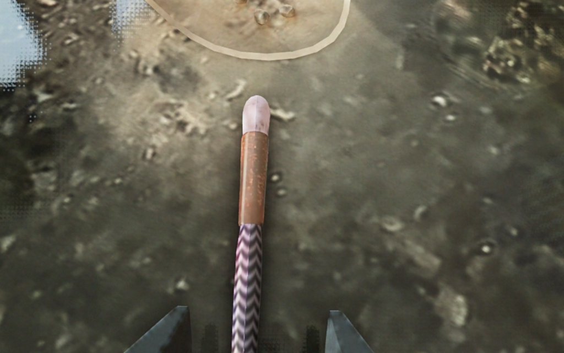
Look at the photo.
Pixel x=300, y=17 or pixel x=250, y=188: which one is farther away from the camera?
Pixel x=300, y=17
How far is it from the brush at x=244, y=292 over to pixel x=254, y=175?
About 3.6 centimeters
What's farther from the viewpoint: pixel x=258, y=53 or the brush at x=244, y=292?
Pixel x=258, y=53
